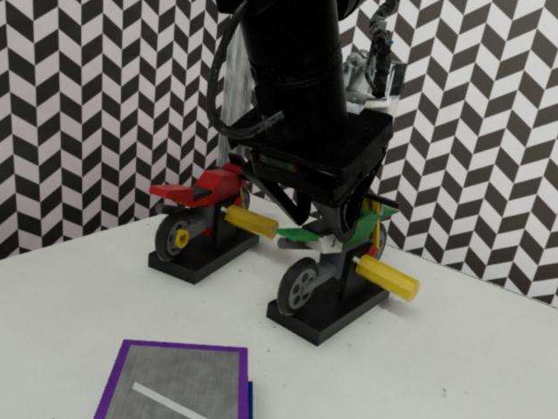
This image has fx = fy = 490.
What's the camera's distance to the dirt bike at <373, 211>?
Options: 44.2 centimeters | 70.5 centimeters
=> 44.2 centimeters
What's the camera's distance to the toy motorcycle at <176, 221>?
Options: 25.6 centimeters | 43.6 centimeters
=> 43.6 centimeters
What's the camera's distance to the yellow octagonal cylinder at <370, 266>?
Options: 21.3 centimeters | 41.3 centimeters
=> 41.3 centimeters
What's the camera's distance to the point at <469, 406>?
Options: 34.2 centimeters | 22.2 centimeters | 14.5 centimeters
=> 34.2 centimeters
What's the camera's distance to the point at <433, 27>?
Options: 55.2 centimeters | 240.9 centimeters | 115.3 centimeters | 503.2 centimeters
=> 55.2 centimeters
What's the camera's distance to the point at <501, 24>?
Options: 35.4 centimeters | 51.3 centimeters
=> 51.3 centimeters
